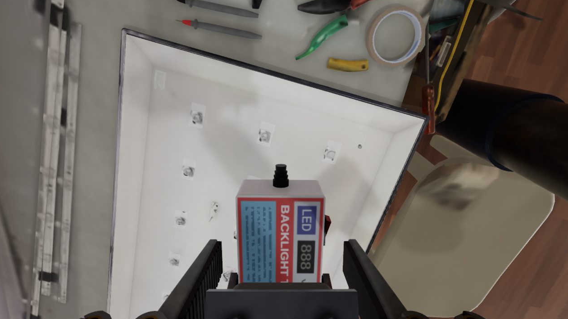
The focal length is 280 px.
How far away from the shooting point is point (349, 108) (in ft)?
1.569

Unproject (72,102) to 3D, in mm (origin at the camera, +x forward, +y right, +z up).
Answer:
(495, -379, 102)

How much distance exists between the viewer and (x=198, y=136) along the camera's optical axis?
1.691 ft

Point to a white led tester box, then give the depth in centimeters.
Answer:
(264, 212), 17.3 centimeters

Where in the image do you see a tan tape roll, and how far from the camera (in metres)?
(380, 16), 0.426 metres

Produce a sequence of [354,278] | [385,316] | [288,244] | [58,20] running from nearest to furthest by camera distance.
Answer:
[385,316] → [354,278] → [288,244] → [58,20]

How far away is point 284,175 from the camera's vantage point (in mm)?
183

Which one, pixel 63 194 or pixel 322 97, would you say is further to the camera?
pixel 63 194

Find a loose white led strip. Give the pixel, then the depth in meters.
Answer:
(52, 46), 0.456 meters

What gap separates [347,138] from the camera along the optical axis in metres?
0.511

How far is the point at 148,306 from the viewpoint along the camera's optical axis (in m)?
0.672

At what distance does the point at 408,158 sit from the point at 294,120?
0.705ft

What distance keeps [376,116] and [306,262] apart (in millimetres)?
364

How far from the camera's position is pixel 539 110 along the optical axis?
1.740 feet

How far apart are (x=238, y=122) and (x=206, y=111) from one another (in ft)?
0.195

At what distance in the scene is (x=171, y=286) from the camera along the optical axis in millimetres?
646

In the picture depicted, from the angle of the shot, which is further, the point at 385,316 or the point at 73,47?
the point at 73,47

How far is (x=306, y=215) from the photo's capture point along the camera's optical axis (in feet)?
0.570

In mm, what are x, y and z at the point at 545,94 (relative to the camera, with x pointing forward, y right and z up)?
(573, 541, 135)

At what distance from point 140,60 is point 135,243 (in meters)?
0.389

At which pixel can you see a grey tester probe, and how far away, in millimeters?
(224, 8), 429 millimeters
